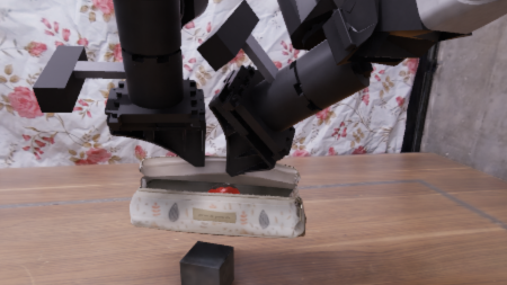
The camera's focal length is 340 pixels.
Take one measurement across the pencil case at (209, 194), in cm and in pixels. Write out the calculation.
Physical span ≈ 20.0 cm
Edge pixels: (137, 189), (302, 201)
Apparent span = √((302 − 137)² + (201 − 189)²) = 165 px
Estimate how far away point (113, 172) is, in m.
0.879
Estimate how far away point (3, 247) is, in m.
0.531
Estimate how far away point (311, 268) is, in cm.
49.5
